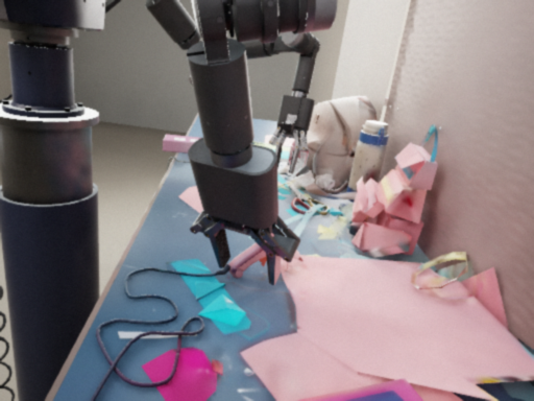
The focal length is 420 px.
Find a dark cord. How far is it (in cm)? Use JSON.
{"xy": [192, 333], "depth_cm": 53.9}
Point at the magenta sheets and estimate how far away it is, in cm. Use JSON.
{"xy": [403, 384], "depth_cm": 48.6}
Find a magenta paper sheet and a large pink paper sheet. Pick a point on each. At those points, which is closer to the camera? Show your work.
Magenta paper sheet: at (198, 373), depth ≈ 48.8 cm
Large pink paper sheet: at (385, 305), depth ≈ 66.2 cm
Depths: 48.8 < 66.2
Closer to the camera: magenta paper sheet
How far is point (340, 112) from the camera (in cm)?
116.9
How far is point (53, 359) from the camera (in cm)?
87.1
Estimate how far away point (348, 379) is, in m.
0.509
